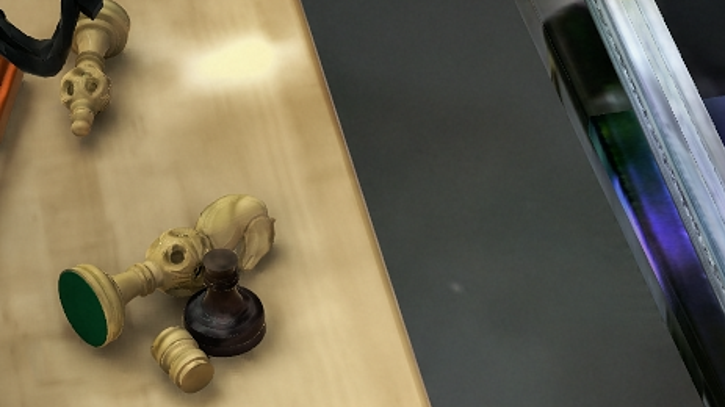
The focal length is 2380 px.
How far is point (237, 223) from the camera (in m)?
0.89
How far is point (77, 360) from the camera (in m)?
0.86
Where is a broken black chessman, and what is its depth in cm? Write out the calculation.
Pixel: (209, 320)
Endpoints: (203, 278), (243, 353)
Apparent size = √((243 - 203)² + (353 - 278)²) = 85 px
Actual size ≈ 3.1 cm
Depth = focal length · actual size / apparent size = 2380 · 3.1 / 85 = 86.8 cm
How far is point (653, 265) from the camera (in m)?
1.10
